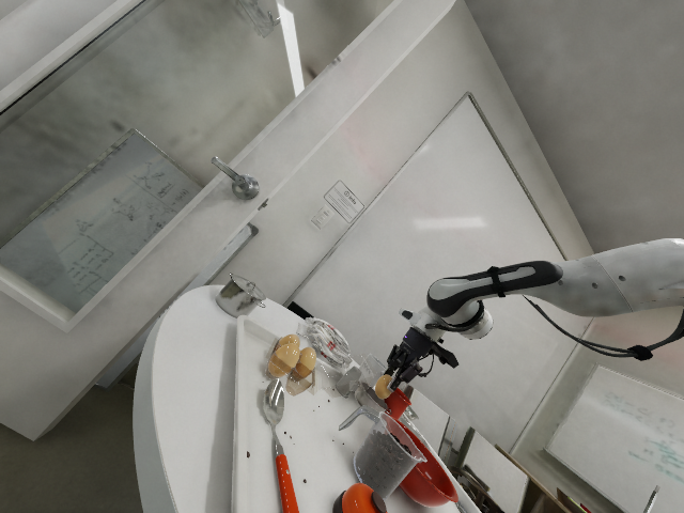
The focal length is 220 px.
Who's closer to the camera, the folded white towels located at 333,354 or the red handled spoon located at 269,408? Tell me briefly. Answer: The red handled spoon sits closer.
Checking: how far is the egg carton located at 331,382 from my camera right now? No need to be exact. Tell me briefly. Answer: The camera is 0.45m from the egg carton located at 331,382.
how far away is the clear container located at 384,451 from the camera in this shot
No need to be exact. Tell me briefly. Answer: Roughly 0.33m.
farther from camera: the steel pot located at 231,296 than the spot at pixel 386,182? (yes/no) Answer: no
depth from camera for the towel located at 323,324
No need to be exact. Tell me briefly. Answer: That's 0.76m.
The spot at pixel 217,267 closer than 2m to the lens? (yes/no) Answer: yes
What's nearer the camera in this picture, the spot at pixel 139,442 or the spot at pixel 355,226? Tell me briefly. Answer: The spot at pixel 139,442 is closer.
